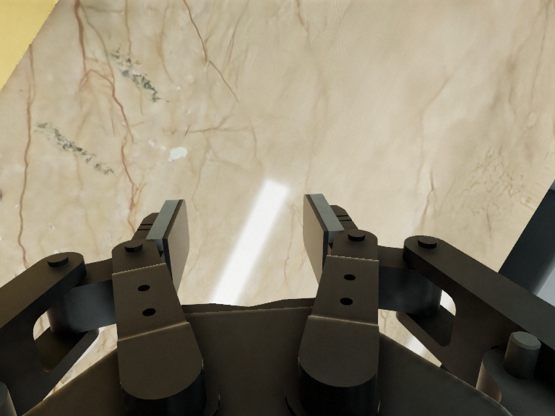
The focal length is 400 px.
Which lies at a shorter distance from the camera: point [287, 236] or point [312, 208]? point [312, 208]
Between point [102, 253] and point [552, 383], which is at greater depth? point [102, 253]
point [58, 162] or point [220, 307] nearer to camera point [220, 307]
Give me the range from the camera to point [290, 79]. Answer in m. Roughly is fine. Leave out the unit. 0.25
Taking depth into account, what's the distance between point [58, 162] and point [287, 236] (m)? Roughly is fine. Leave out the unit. 0.15
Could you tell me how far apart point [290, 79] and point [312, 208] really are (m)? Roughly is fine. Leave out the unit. 0.14
